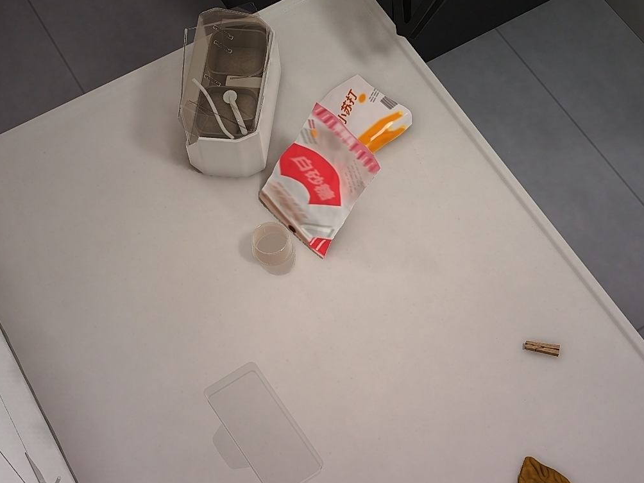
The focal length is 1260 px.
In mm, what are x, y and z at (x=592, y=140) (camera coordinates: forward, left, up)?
(2464, -529, 198)

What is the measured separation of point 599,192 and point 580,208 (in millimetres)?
52

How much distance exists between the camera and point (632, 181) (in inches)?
95.00

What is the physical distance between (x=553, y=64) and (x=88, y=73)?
3.134 ft

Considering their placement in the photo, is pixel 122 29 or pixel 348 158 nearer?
pixel 348 158

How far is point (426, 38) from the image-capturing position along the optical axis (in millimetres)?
2505

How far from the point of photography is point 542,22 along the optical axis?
8.570ft

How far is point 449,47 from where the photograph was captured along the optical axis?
2573mm

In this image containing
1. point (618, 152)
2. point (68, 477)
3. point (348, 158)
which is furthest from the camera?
point (618, 152)

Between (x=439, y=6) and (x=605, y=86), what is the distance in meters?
1.13

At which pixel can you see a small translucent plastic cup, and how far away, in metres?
[269,253], 1.405 metres

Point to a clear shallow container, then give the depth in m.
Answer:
(260,446), 1.323 m

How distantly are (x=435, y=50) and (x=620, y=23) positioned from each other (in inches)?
15.47

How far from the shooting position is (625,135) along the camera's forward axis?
246.6cm

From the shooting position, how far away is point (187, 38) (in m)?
2.64

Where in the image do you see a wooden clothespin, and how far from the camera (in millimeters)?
[544,347], 1358 millimeters

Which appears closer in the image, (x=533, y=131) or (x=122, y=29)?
(x=533, y=131)

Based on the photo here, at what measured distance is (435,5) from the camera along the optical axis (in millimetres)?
1483

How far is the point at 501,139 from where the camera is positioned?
2476mm

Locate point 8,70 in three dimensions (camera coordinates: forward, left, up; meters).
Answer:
(2.622, 0.652, 0.355)
